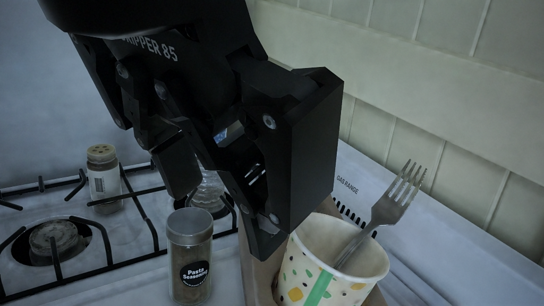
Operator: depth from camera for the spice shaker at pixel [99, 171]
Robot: 22.9in
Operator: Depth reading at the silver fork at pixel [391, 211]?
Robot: 14.1in
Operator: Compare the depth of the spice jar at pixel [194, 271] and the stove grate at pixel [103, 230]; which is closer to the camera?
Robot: the spice jar
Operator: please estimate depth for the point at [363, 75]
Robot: 22.5in
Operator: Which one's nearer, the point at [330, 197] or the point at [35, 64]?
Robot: the point at [330, 197]
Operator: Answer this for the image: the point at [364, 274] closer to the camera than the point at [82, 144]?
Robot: yes
